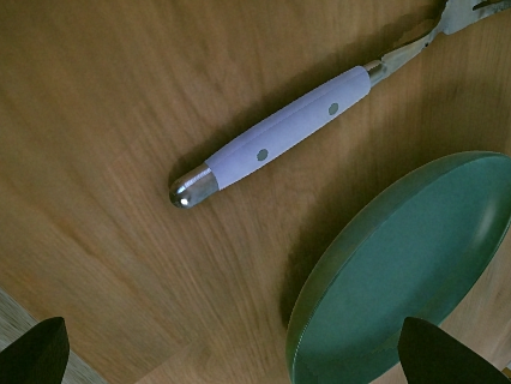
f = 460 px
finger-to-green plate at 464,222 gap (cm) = 27.0
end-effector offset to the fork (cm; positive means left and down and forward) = (-0.8, -1.4, 7.4)
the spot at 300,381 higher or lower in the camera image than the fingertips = lower
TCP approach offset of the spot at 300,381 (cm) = 11.4
